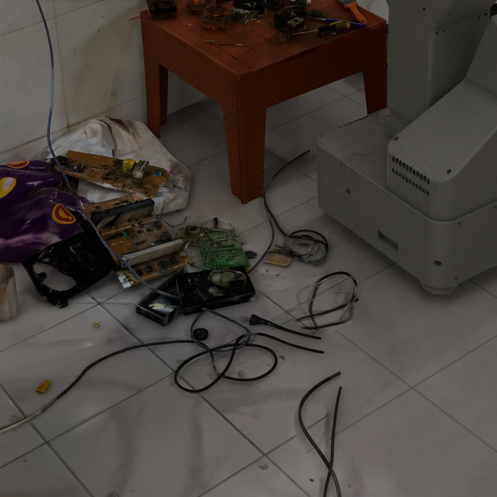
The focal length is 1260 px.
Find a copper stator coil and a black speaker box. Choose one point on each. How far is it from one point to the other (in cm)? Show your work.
Copper stator coil: pixel (217, 13), depth ~ 337.8 cm
Black speaker box: pixel (196, 286), depth ~ 302.6 cm
Difference in the image plane ~ 72.1 cm
Depth difference = 337.8 - 302.6 = 35.2 cm
Distance = sqrt(difference in the image plane**2 + depth difference**2) = sqrt(72.1**2 + 35.2**2) = 80.2 cm
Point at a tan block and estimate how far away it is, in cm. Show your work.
Pixel: (279, 261)
Edge pixels: (266, 257), (290, 262)
Size in the image = sqrt((290 - 266)**2 + (262 - 257)**2) = 25 px
Real size ~ 6.4 cm
Depth = focal length * real size / size in the image = 1260 * 6.4 / 25 = 322.6 cm
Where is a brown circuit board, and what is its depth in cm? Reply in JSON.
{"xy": [141, 174], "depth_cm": 332.1}
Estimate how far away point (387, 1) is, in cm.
294.4
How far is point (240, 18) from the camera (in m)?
3.42
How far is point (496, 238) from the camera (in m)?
2.96
